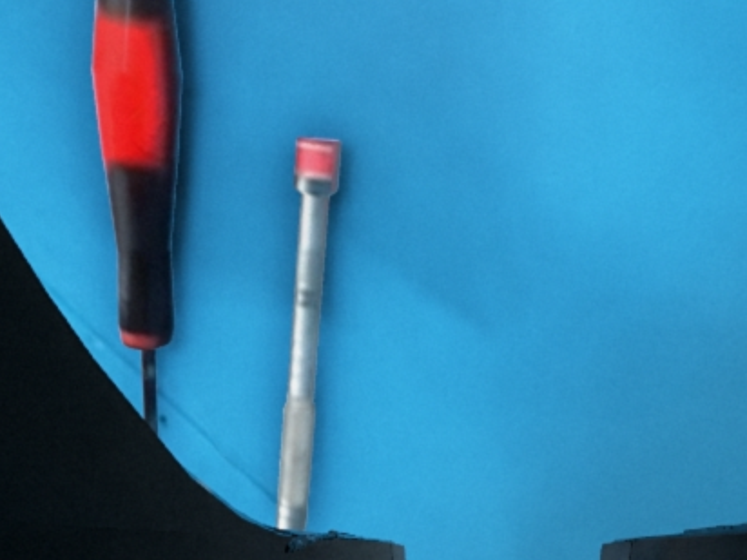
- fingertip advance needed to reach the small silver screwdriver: 2.8 inches.
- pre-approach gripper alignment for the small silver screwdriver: Left 1.4 inches, then up 1.3 inches.
